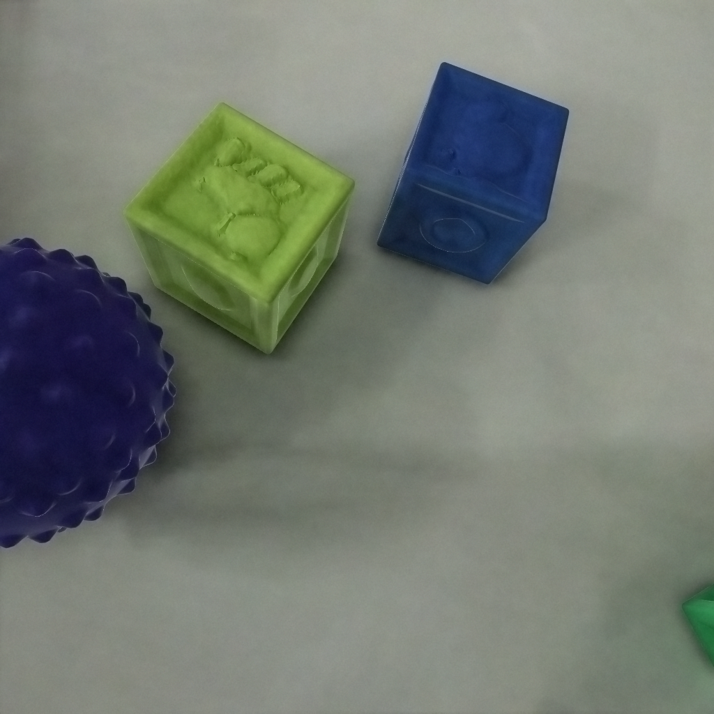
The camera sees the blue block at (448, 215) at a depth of 21.0 cm.
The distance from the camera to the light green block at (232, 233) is 17.4 cm.
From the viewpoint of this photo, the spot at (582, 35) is 30.5 cm away.
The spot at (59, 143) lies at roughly 23.3 cm from the camera.
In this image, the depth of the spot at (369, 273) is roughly 23.8 cm.
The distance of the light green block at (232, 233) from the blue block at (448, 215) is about 8.3 cm.
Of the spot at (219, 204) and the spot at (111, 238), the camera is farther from the spot at (111, 238).
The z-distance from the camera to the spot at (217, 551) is 19.5 cm.
